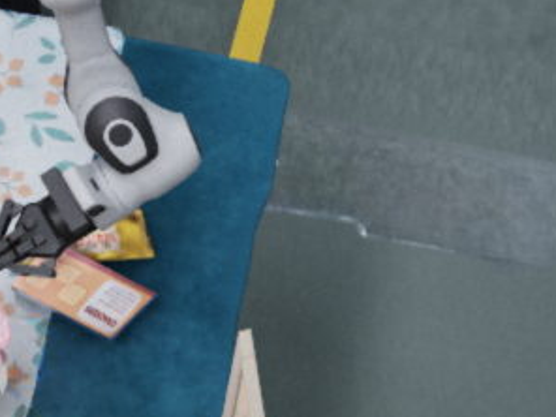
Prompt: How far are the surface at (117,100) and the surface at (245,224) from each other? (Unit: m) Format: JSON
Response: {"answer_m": 0.50}

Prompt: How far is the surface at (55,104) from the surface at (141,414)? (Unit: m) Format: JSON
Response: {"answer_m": 0.49}

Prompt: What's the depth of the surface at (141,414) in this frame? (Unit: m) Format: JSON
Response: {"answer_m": 4.43}

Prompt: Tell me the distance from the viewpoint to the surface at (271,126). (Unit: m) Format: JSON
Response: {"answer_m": 4.58}

